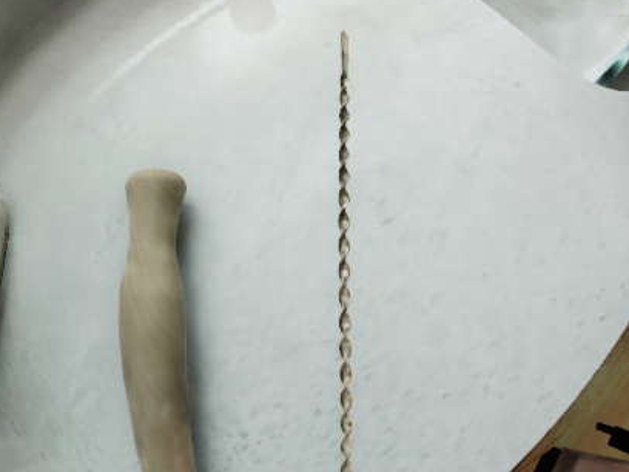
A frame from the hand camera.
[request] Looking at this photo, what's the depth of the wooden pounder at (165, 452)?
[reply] 152 millimetres
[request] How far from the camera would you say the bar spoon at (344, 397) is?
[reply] 127 millimetres
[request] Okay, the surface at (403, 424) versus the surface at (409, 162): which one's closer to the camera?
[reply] the surface at (403, 424)
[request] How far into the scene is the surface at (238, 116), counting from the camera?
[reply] 228 millimetres
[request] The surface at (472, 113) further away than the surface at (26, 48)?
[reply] no
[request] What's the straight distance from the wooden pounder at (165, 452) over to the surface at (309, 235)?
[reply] 145 millimetres
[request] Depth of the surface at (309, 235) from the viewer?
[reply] 206 millimetres
